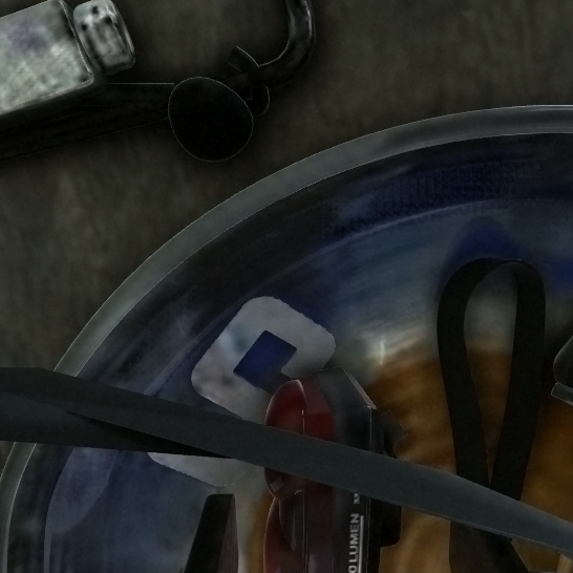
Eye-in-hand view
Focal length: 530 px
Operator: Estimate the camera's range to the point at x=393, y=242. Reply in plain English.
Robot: Measured from the camera, the point at x=393, y=242 is 0.145 m away.
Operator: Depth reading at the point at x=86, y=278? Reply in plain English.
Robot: Seen from the camera, the point at x=86, y=278 lies at a depth of 0.171 m.
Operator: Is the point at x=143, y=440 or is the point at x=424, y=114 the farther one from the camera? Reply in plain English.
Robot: Comparing the point at x=143, y=440 with the point at x=424, y=114, the object at greater depth is the point at x=424, y=114.
